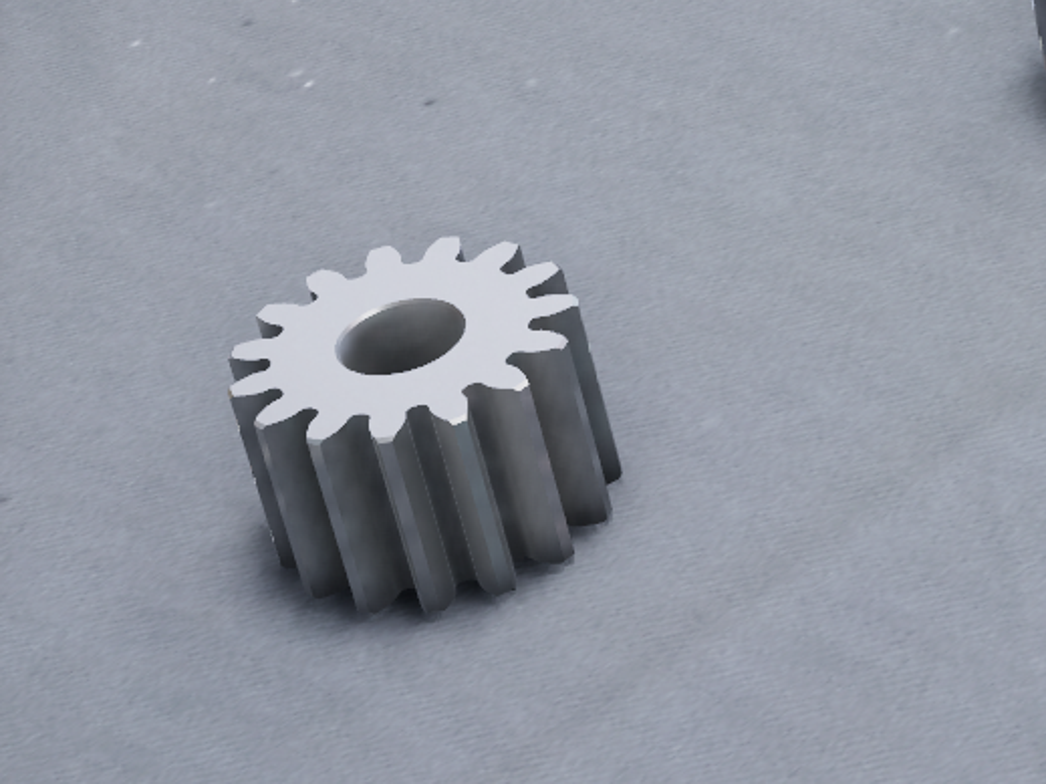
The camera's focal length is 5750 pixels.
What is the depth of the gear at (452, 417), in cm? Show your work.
True span ≈ 4.2 cm
Endpoints: (252, 471), (598, 379)
Apparent span = √((598 - 252)² + (471 - 379)²) = 358 px
Distance from the camera = focal length × true span / apparent span = 5750 × 4.2 / 358 = 67.5 cm
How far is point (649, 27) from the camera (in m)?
0.777
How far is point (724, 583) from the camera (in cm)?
66.6
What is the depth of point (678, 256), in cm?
72.7
